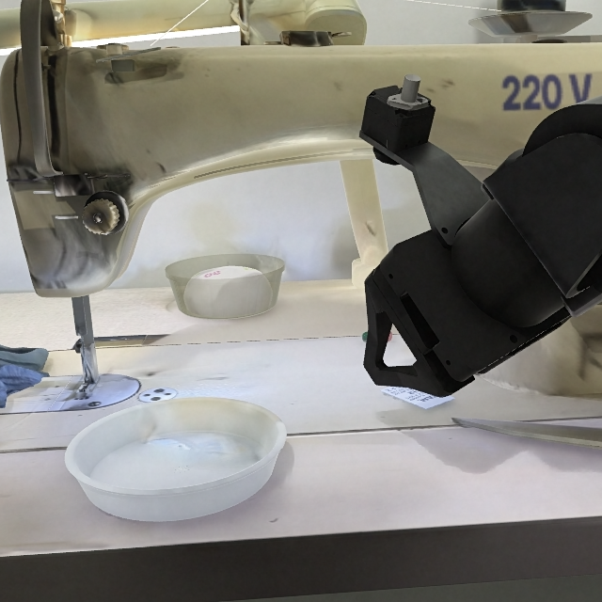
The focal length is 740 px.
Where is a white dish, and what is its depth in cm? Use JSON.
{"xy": [159, 474], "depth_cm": 37.7}
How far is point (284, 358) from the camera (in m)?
0.551
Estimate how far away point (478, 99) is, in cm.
43.1
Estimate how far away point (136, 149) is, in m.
0.426
